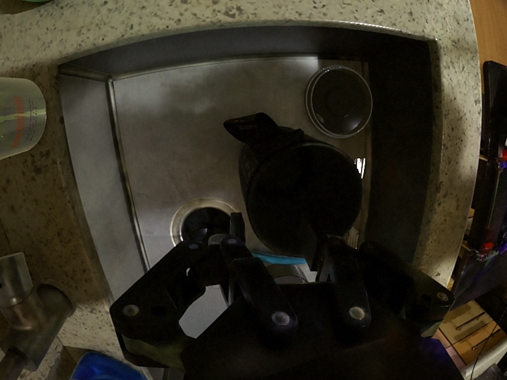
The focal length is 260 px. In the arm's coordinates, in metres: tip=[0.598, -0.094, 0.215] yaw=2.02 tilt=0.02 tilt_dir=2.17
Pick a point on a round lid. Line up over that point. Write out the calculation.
Round lid: pixel (347, 116)
Where the gripper would land: (246, 166)
Gap right in the image ~ 0.155 m
Gap up in the image ~ 0.076 m
Image right, in the arm's axes = (cos(yaw), sin(yaw)) = (cos(2.02), sin(2.02)) = (-0.434, 0.901)
Image up, in the arm's axes = (-sin(yaw), cos(yaw)) = (-0.901, -0.434)
Move = gap right * image right + gap up * image up = 0.155 * (-0.434, 0.901) + 0.076 * (-0.901, -0.434) = (-0.136, 0.107) m
New position = tip + move = (0.598, -0.094) + (-0.136, 0.107) = (0.462, 0.013) m
Length of the move = sqrt((-0.136)**2 + 0.107**2) = 0.173 m
Lined up before the move (within 0.02 m)? 0.173 >= 0.02, so no
